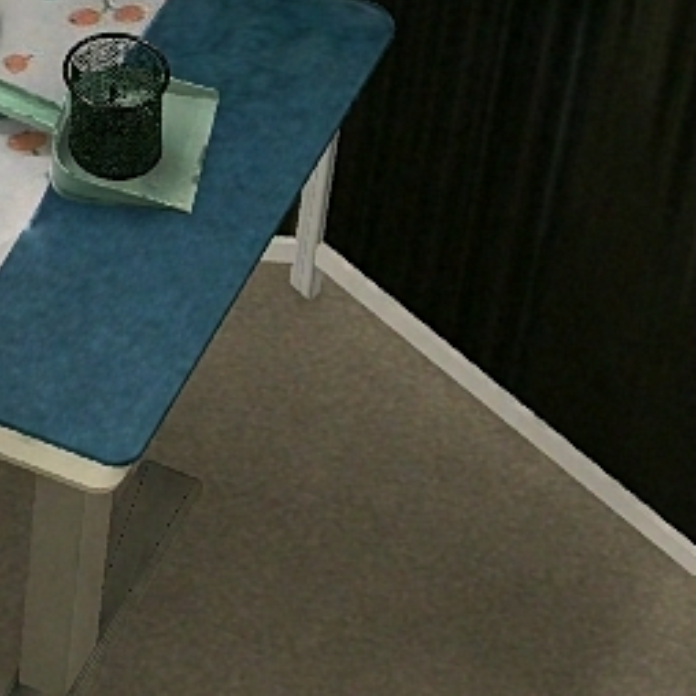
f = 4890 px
(1) Compute the real length of the black mesh pen holder at 119,138. Measure in m. Return JSON.
Solution: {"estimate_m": 0.13}
(2) What's the actual width across the black mesh pen holder at 119,138 in m? Return JSON.
Solution: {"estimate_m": 0.08}
